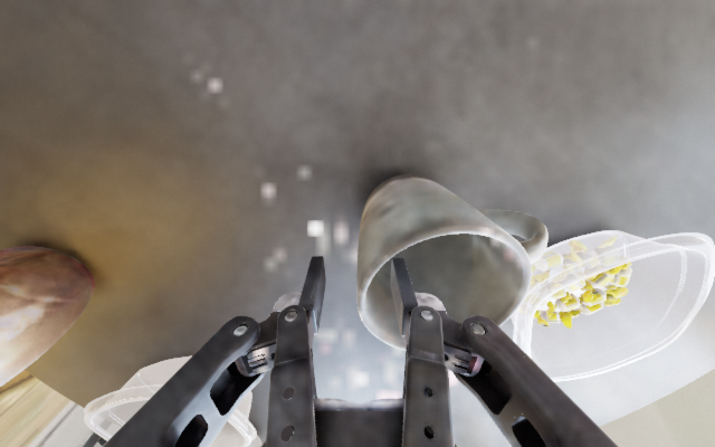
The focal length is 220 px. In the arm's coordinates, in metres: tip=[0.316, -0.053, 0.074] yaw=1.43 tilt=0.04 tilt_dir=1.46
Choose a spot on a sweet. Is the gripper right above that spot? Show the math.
Sweet: pixel (570, 304)
Where the gripper would land: (357, 256)
Offset right in the picture ≈ 0.252 m
Offset up in the picture ≈ -0.118 m
Picture right, in the arm's axes = (cos(yaw), sin(yaw)) = (cos(1.43), sin(1.43)) = (0.140, 0.990)
Picture up, in the arm's axes = (-sin(yaw), cos(yaw)) = (-0.990, 0.140)
Move = offset right × picture right + offset up × picture up = 0.252 × (0.140, 0.990) + (-0.118) × (-0.990, 0.140) = (0.152, 0.233) m
Target = tip + move = (0.316, -0.053) + (0.152, 0.233) = (0.468, 0.180) m
Distance to move = √(0.152² + 0.233²) = 0.278 m
Lined up (within 0.02 m)? 0.278 ≥ 0.02, so no
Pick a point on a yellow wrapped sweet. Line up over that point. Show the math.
Yellow wrapped sweet: pixel (619, 278)
Where the gripper would land: (357, 256)
Offset right in the picture ≈ 0.290 m
Offset up in the picture ≈ -0.080 m
Picture right, in the arm's axes = (cos(yaw), sin(yaw)) = (cos(1.43), sin(1.43)) = (0.140, 0.990)
Picture up, in the arm's axes = (-sin(yaw), cos(yaw)) = (-0.990, 0.140)
Move = offset right × picture right + offset up × picture up = 0.290 × (0.140, 0.990) + (-0.080) × (-0.990, 0.140) = (0.120, 0.276) m
Target = tip + move = (0.316, -0.053) + (0.120, 0.276) = (0.436, 0.223) m
Distance to move = √(0.120² + 0.276²) = 0.301 m
Lined up to begin with (within 0.02 m)? 0.301 ≥ 0.02, so no
